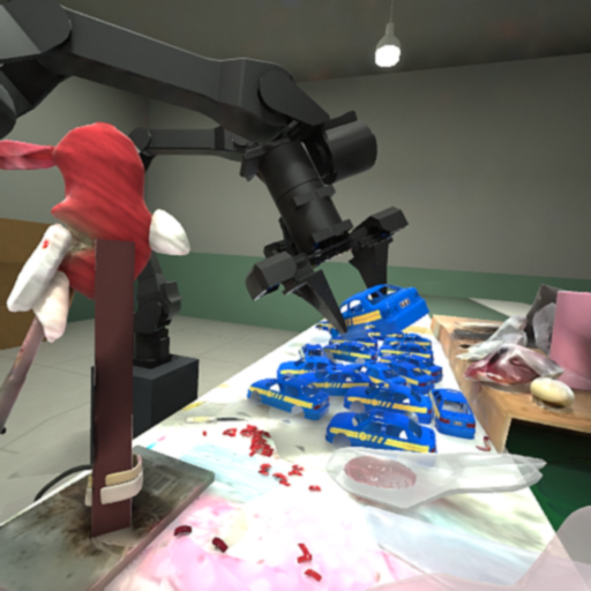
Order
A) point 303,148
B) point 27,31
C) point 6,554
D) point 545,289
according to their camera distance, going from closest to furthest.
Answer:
point 6,554 → point 27,31 → point 303,148 → point 545,289

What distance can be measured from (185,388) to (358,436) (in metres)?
0.41

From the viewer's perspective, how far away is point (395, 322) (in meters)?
0.28

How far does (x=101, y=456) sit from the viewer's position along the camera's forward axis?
0.23 meters

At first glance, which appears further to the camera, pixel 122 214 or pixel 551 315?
pixel 551 315

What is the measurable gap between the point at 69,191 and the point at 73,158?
0.068 feet

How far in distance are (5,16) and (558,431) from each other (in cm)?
77.8

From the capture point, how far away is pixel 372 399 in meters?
0.49

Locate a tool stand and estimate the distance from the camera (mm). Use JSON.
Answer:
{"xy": [31, 558], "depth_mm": 220}

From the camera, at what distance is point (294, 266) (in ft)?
1.01

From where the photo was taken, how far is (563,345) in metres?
0.52

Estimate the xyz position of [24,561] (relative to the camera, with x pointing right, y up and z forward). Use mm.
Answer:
(-180, -176, 217)

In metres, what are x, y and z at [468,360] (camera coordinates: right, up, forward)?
(0.301, -0.114, 0.572)

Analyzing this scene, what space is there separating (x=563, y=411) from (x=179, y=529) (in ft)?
1.53

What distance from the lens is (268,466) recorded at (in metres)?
0.34

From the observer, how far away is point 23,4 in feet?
0.80

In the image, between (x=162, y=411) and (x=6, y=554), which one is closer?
(x=6, y=554)

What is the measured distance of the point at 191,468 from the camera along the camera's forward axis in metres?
0.33
